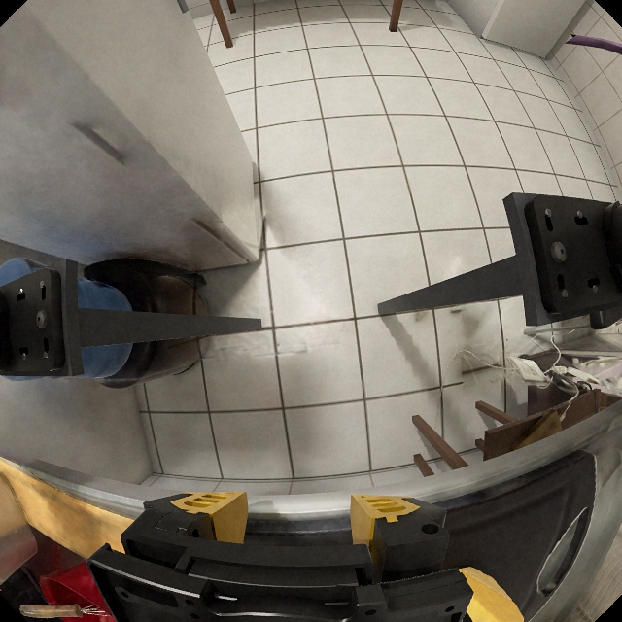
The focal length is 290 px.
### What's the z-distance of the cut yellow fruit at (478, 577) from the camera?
I'd estimate 10.1 cm.

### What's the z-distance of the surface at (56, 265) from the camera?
I'd estimate 14.7 cm.

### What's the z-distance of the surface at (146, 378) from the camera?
I'd estimate 81.1 cm.

